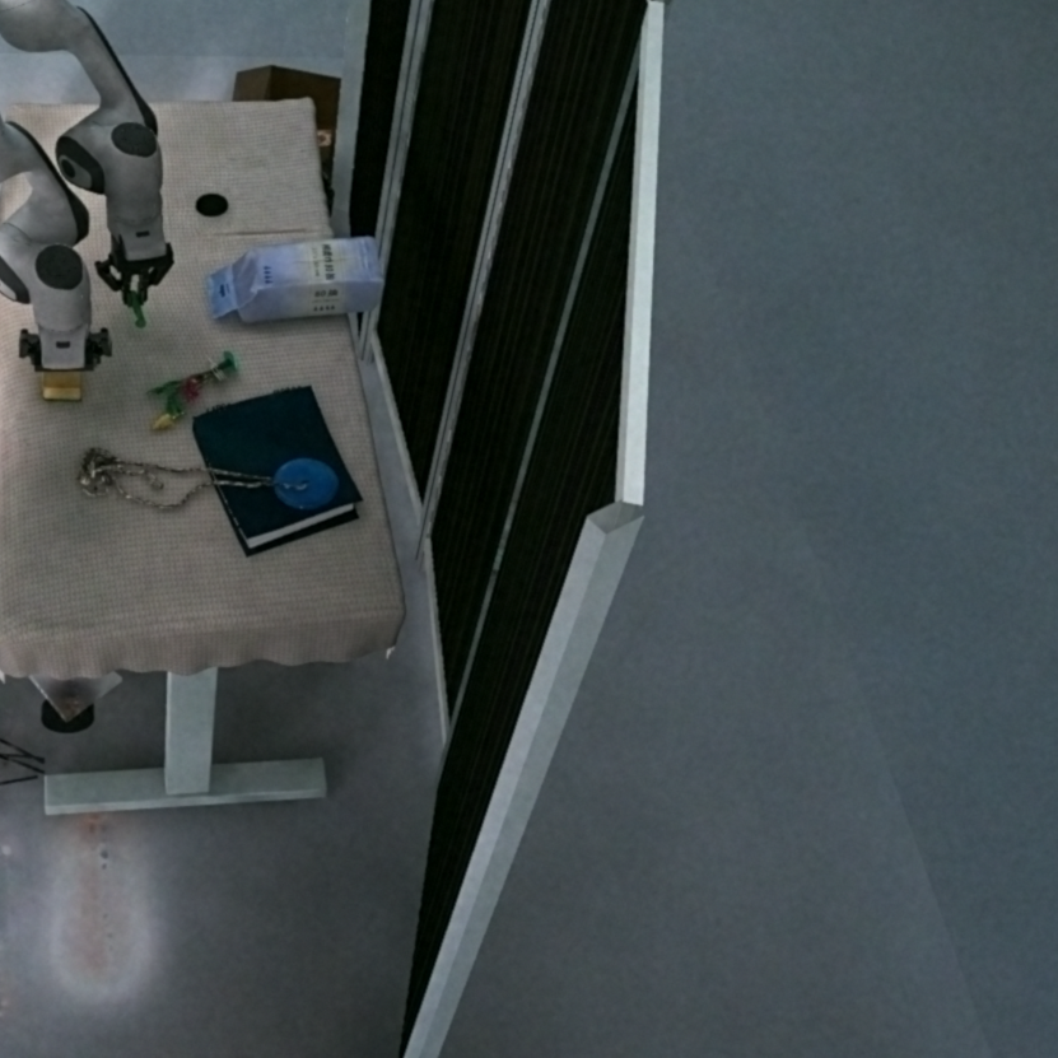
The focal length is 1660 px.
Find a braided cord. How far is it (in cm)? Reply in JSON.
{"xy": [83, 478], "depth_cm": 256.6}
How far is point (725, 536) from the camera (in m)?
3.591
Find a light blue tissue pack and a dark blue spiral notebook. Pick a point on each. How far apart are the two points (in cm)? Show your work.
Light blue tissue pack: pixel (329, 273), depth ≈ 281.9 cm
Dark blue spiral notebook: pixel (273, 432), depth ≈ 266.9 cm
Gap across the image ≈ 28.7 cm
Depth gap = 281.9 - 266.9 = 15.0 cm
Total distance = √(gap across the image² + depth gap²) = √(28.7² + 15.0²) = 32.4 cm
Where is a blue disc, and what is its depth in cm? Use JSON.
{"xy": [311, 467], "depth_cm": 260.5}
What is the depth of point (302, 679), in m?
3.265
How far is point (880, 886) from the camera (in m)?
3.072
